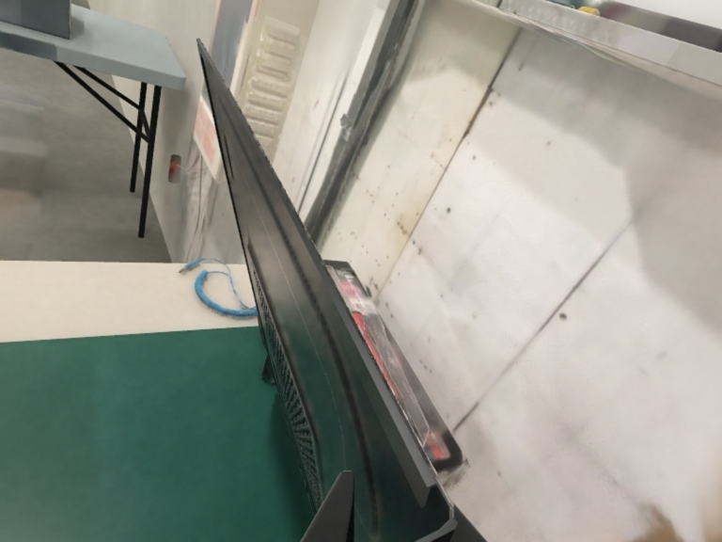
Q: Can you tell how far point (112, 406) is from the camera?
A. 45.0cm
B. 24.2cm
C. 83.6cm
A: A.
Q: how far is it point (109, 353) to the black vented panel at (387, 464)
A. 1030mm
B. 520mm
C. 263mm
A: B.
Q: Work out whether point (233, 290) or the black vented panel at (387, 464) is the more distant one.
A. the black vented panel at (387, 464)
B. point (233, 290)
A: B.
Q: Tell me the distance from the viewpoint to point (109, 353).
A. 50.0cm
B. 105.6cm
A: A.
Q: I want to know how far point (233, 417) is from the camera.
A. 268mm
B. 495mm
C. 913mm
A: B.
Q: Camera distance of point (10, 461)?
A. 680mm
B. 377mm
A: B.
